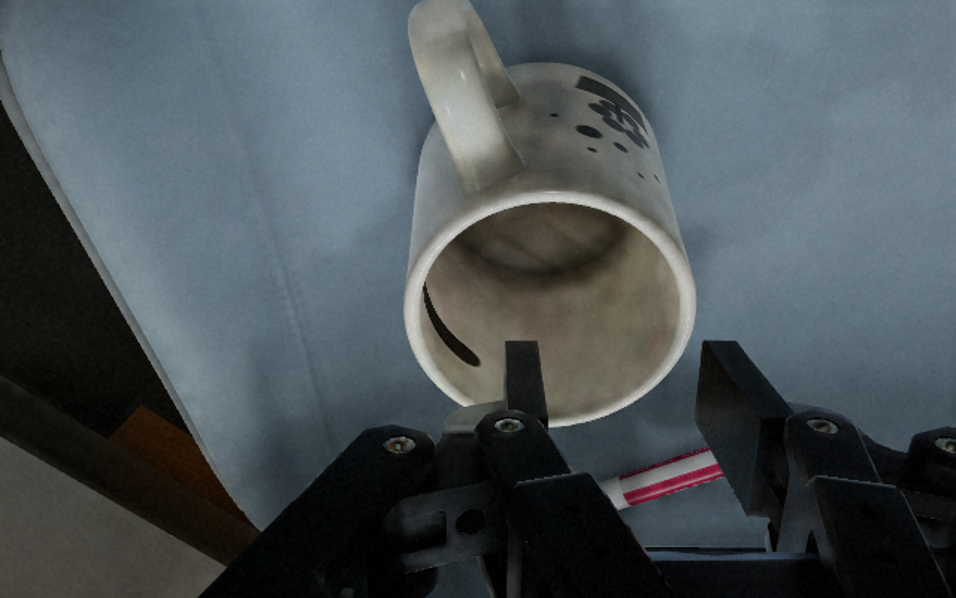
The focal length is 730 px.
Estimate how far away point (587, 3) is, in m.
0.264
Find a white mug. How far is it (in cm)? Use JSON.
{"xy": [554, 233], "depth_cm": 31.3}
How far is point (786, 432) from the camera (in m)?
0.125
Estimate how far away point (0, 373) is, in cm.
121.7
